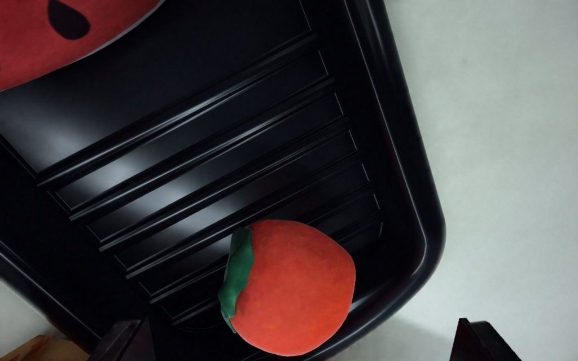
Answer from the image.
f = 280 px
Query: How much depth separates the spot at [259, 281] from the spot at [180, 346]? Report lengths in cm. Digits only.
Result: 5
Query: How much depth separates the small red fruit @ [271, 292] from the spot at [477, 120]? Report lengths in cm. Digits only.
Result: 5
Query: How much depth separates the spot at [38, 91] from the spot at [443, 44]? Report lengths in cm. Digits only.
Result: 2
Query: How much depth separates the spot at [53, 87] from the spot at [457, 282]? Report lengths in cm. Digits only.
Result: 8
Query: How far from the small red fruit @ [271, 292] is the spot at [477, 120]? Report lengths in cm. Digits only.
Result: 13
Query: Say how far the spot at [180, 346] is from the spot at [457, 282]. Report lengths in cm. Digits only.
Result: 16
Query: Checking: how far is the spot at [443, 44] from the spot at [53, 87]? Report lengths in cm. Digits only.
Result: 16
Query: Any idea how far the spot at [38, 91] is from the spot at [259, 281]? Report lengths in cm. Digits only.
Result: 10
